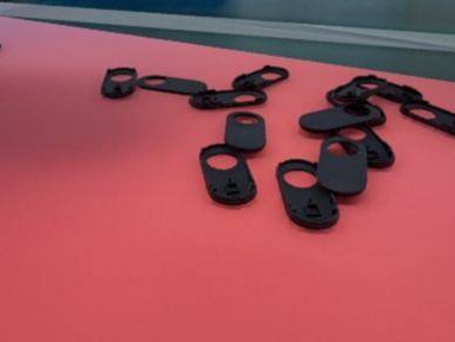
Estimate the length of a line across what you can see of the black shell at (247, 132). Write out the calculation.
Physical size ≈ 1.4 cm
Edge pixels: (225, 132), (265, 132)
Size in pixels = 265 - 225 = 40 px
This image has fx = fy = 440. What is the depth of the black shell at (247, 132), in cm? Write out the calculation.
Distance = focal length × physical size / size in pixels = 440 × 1.4 / 40 = 15.4 cm
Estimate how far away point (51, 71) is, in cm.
20.9
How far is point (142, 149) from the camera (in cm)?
14.8
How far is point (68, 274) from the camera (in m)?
0.10
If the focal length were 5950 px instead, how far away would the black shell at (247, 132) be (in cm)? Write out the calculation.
Distance = focal length × physical size / size in pixels = 5950 × 1.4 / 40 = 208.2 cm
